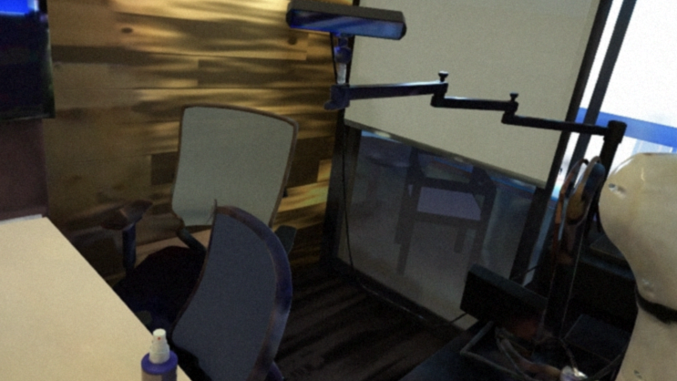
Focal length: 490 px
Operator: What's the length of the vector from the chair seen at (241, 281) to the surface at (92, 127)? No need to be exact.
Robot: 0.9 m
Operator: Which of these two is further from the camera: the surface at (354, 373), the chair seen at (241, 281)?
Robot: the surface at (354, 373)
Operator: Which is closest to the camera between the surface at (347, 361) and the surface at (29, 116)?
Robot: the surface at (29, 116)
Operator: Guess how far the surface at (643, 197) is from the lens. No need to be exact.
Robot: 0.4 m
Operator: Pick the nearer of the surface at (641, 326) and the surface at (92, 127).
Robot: the surface at (641, 326)
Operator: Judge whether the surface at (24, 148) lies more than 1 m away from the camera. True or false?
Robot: true
